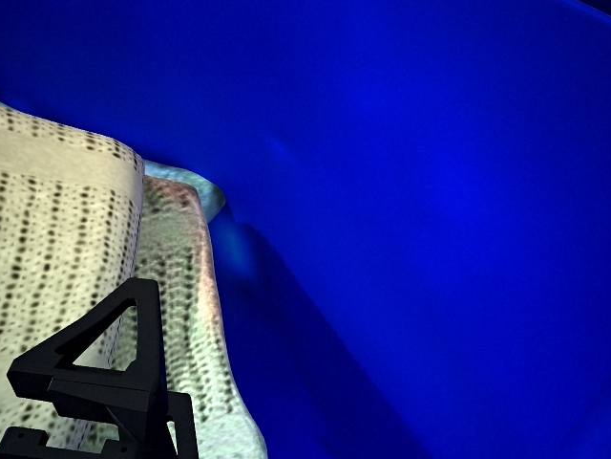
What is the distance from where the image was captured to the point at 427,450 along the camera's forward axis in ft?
3.172

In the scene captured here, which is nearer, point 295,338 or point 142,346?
point 142,346

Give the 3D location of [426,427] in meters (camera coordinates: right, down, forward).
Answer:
(0.105, 0.171, 0.943)

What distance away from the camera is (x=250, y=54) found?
766mm

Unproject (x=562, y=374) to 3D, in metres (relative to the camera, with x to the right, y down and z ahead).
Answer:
(0.188, 0.106, 0.796)

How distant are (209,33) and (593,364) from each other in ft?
1.178

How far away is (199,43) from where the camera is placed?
789mm

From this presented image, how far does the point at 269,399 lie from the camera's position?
3.506ft

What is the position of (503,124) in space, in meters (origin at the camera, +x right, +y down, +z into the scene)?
(0.123, -0.065, 0.676)

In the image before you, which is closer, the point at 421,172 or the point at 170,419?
the point at 170,419

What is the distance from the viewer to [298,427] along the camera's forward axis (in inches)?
42.23

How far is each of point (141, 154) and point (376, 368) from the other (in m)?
0.269

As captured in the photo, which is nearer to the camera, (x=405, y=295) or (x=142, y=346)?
(x=142, y=346)

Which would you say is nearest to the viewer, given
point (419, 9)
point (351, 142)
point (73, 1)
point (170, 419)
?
point (170, 419)

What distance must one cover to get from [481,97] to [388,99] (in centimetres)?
7.1

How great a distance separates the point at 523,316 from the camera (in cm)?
77.9

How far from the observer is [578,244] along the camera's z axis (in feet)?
2.313

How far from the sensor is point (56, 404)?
0.453m

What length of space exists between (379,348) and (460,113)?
10.90 inches

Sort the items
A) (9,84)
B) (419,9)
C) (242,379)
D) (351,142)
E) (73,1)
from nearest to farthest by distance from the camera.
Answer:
(419,9), (351,142), (73,1), (9,84), (242,379)

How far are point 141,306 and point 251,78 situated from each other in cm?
32.4

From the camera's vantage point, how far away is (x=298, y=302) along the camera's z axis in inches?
36.55

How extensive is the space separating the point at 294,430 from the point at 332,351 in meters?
0.167
